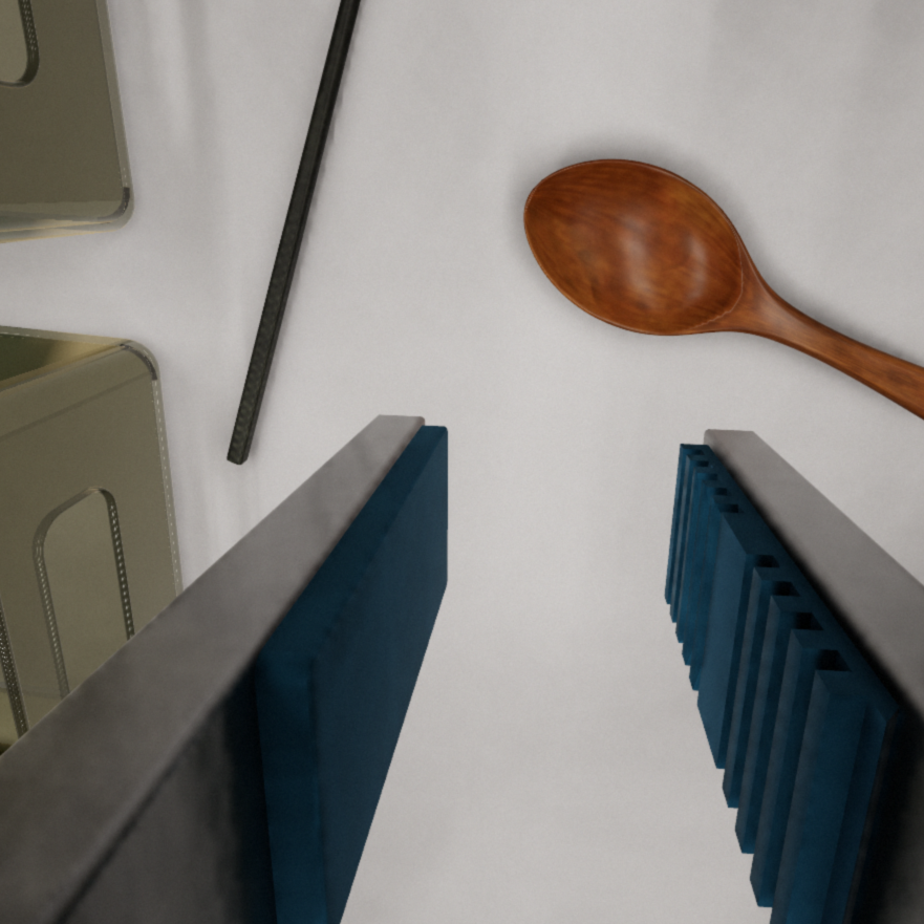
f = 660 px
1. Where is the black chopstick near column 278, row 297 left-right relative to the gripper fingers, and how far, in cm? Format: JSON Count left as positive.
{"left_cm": 8.5}
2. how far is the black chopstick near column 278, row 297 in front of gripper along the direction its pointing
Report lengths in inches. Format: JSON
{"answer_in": 4.9}
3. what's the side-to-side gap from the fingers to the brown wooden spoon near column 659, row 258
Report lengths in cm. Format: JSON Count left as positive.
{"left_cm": -2.9}
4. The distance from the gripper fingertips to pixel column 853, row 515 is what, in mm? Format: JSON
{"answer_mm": 169}
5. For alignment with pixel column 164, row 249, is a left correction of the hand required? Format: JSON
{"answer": true}
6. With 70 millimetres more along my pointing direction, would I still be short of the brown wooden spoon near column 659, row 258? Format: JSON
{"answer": true}
